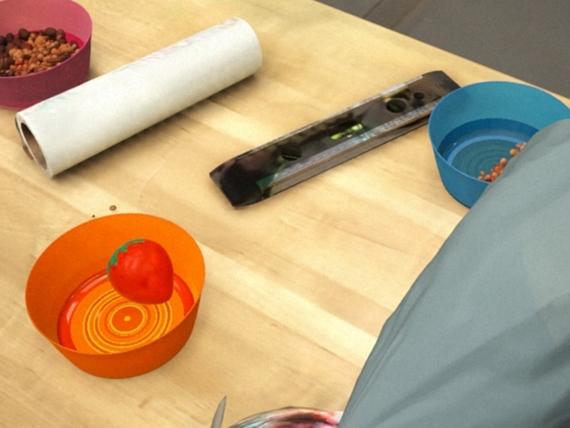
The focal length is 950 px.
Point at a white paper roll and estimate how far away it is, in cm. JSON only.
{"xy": [200, 73], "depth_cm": 80.3}
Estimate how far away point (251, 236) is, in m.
0.727
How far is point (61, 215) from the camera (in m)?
0.744
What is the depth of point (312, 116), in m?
0.824
